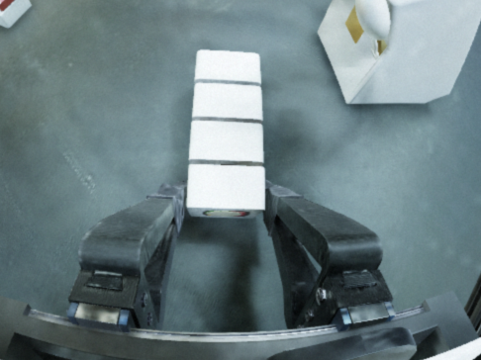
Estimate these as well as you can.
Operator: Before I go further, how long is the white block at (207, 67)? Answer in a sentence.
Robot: It's 3.6 centimeters long.
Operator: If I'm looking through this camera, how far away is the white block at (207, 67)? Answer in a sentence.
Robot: It's roughly 14.8 centimeters from the lens.
